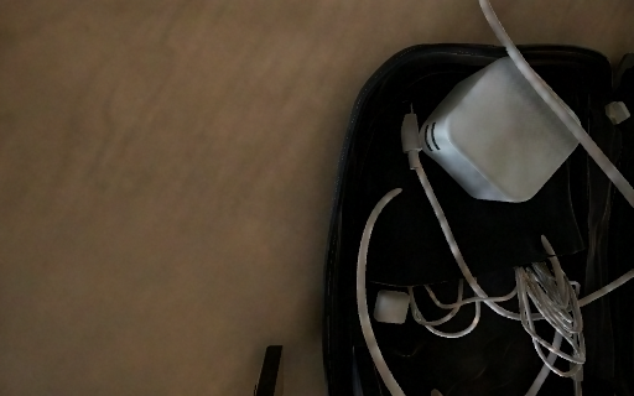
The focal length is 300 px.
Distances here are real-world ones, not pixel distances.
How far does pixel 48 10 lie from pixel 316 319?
161 mm

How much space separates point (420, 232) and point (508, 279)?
66mm

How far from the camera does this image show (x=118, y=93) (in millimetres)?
115

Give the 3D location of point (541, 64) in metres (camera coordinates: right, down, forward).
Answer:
(0.109, -0.064, 0.146)

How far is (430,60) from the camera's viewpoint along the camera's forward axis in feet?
0.404

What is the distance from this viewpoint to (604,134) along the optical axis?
0.153 m

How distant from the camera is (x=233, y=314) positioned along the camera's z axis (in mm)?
134

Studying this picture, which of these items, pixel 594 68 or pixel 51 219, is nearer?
pixel 51 219

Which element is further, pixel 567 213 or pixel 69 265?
pixel 567 213

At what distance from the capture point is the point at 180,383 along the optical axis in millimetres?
133

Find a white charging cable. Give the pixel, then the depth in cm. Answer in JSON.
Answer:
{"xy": [539, 88], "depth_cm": 10.4}

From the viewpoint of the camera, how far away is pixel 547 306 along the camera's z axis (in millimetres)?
135

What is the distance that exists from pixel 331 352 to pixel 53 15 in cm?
16.7

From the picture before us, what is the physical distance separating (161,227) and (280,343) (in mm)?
75

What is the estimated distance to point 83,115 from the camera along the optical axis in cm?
11.3

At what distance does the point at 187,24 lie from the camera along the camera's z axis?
4.63 inches

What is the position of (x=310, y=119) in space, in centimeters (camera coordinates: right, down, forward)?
(-0.3, -3.4, 13.2)
